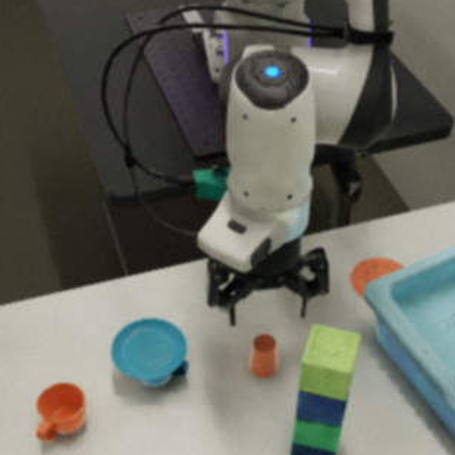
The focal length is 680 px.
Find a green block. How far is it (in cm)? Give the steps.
Location: (319, 363)
Edge pixels: (320, 394), (336, 328)
Apparent size = √((336 − 320)² + (394 − 328)²) = 68 px
Actual size ≈ 7.3 cm
Depth = focal length × actual size ÷ apparent size = 680 × 7.3 ÷ 68 = 73.0 cm
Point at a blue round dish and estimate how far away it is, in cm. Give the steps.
Location: (151, 347)
Edge pixels: (111, 349), (186, 349)
Apparent size = 186 − 111 = 75 px
Actual size ≈ 9.7 cm
Depth = focal length × actual size ÷ apparent size = 680 × 9.7 ÷ 75 = 87.9 cm
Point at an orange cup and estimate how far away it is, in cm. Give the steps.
Location: (267, 352)
Edge pixels: (264, 334), (264, 378)
Apparent size = 378 − 334 = 44 px
Actual size ≈ 6.3 cm
Depth = focal length × actual size ÷ apparent size = 680 × 6.3 ÷ 44 = 97.4 cm
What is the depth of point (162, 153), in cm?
105.9
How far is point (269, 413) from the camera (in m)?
0.908
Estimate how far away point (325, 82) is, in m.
0.681
